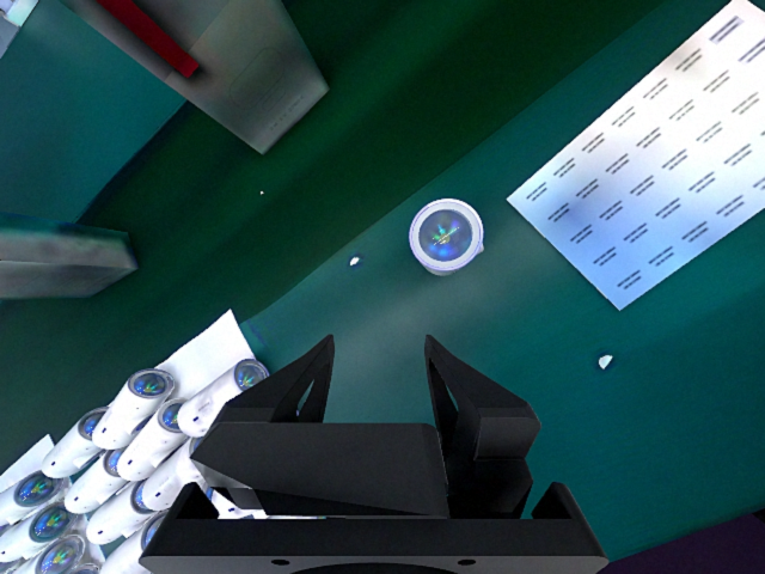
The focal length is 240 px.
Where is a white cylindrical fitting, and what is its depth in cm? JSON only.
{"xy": [87, 490], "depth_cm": 30.7}
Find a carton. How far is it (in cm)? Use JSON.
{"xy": [43, 267], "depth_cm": 27.3}
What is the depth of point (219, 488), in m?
0.080
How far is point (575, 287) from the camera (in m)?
0.228
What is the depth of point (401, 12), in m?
0.264
